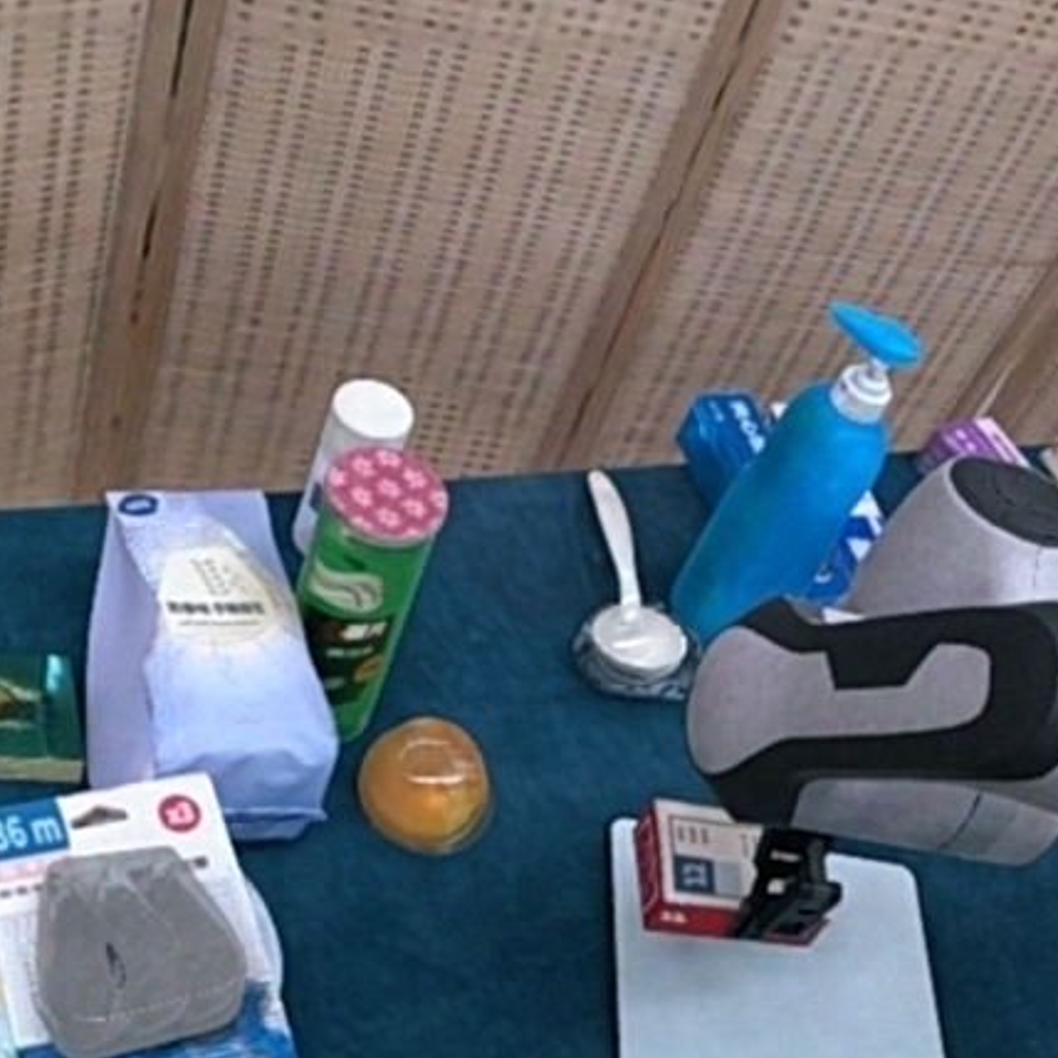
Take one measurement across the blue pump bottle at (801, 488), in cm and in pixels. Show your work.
Actual span ≈ 8.0 cm
Edges: (751, 460), (849, 515)
Apparent span = √((849 − 751)² + (515 − 460)²) = 112 px
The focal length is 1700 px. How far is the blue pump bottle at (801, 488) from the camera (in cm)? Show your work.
Depth = focal length × actual span ÷ apparent span = 1700 × 8.0 ÷ 112 = 121.4 cm
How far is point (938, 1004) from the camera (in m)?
1.126
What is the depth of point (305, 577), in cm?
101.0
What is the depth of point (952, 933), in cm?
117.5
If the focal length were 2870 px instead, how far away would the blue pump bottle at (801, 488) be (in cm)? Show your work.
Depth = focal length × actual span ÷ apparent span = 2870 × 8.0 ÷ 112 = 205.0 cm
